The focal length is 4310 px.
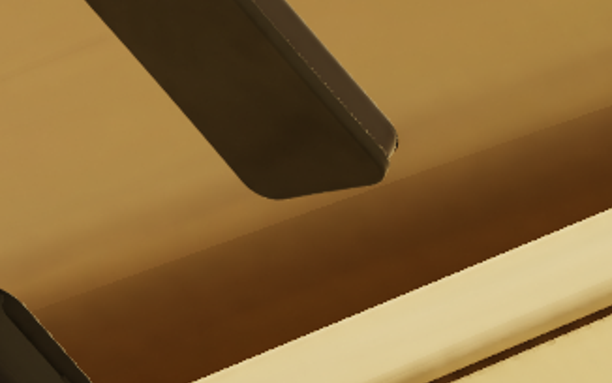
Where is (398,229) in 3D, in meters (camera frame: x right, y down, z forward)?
(0.016, 0.007, 0.750)

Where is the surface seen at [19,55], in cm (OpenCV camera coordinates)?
(-5.2, -2.5, 78.3)

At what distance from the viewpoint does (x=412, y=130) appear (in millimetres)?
754

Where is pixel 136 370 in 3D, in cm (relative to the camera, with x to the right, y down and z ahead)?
(-2.9, 3.1, 74.3)

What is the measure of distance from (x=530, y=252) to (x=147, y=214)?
0.112m

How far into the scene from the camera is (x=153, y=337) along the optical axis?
2.434 feet

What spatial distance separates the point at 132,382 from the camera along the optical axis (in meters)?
0.743

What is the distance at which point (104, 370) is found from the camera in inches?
29.18

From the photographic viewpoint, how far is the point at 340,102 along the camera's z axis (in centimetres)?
47.9

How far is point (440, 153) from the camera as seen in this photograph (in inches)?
29.63

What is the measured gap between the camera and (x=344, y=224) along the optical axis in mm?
748

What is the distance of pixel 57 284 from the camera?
0.739 metres

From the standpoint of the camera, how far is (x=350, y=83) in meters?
0.481
